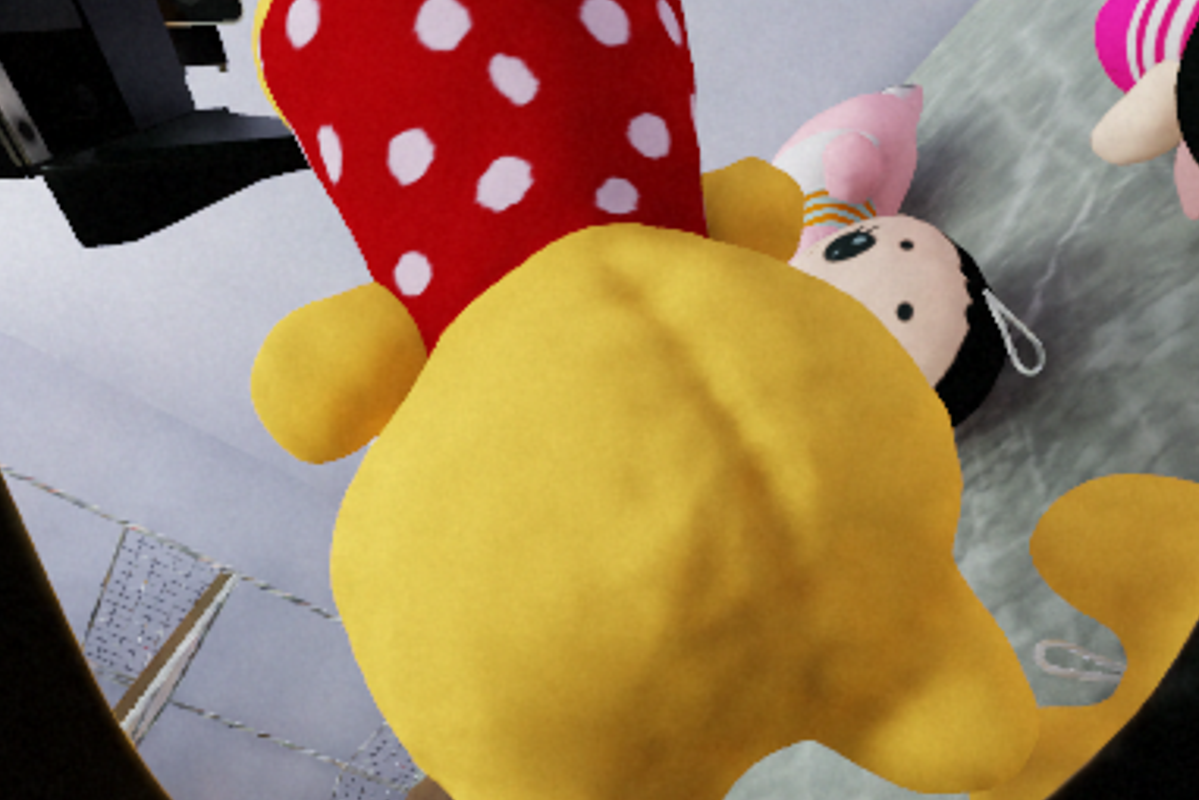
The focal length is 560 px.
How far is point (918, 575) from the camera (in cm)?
7.8
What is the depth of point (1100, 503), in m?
0.13
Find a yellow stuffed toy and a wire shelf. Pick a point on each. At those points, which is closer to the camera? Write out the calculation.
Yellow stuffed toy: at (572, 663), depth ~ 6.9 cm
Wire shelf: at (208, 597), depth ~ 36.9 cm
Compare the depths: 6.9 < 36.9
Answer: yellow stuffed toy
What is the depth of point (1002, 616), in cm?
20.0
